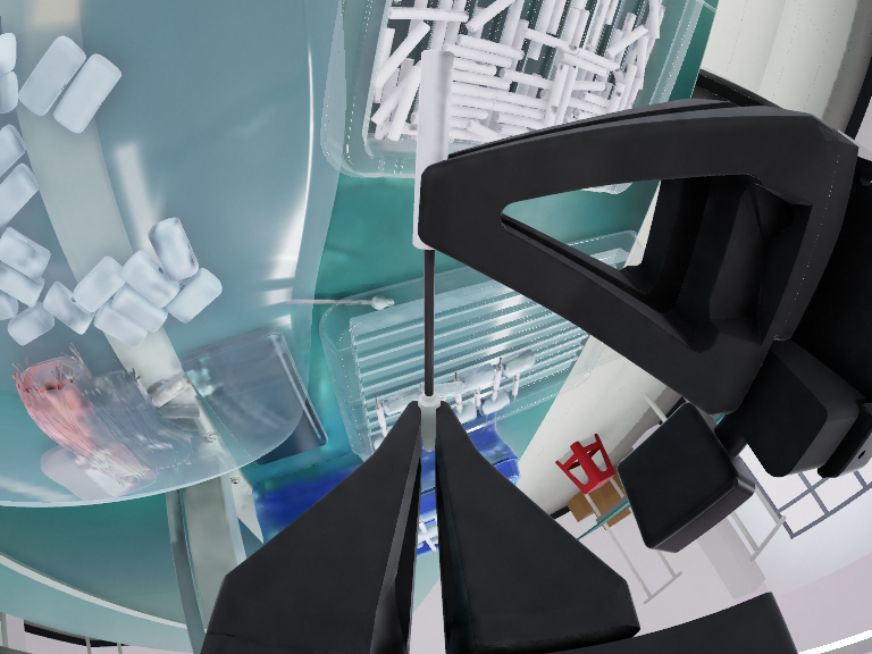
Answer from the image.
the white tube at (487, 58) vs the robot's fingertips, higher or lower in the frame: higher
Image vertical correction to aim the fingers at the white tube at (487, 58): up
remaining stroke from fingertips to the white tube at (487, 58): 13.2 centimeters
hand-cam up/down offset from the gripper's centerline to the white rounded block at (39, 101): 11.3 centimeters up
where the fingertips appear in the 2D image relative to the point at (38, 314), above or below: below
